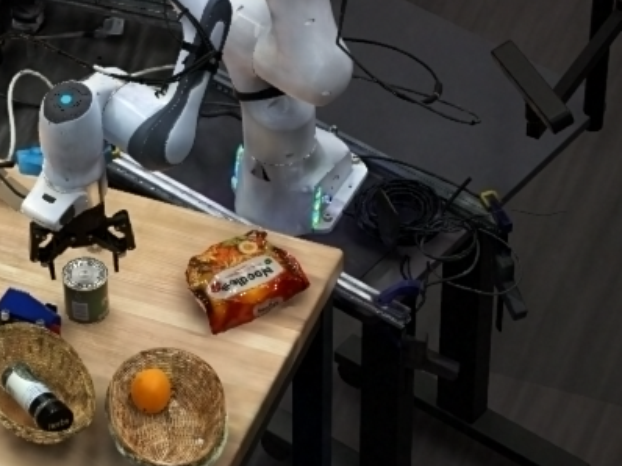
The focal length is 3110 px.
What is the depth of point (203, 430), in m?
4.333
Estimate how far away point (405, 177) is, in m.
4.831
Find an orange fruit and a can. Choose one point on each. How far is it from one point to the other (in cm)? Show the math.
Orange fruit: at (153, 393), depth ≈ 432.9 cm
Can: at (86, 280), depth ≈ 448.3 cm
Difference across the image ≈ 18.5 cm
Depth difference = 448.3 − 432.9 = 15.4 cm
Distance = √(difference across the image² + depth difference²) = √(18.5² + 15.4²) = 24.1 cm
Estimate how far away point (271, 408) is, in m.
4.510
